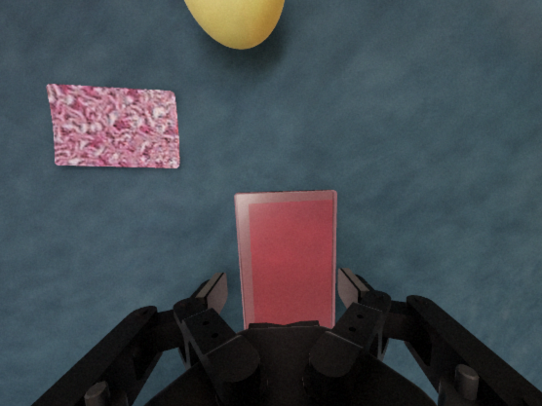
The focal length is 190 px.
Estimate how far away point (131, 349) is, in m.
0.073
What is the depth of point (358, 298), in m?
0.107
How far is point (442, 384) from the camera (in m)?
0.060
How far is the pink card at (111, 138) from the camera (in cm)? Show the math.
Physical size ≈ 5.5 cm
Edges: (111, 166), (113, 87)
Size in the image = √((113 − 111)² + (166 − 87)²) = 79 px
Distance = focal length × physical size ÷ size in the image = 190 × 5.5 ÷ 79 = 13.2 cm
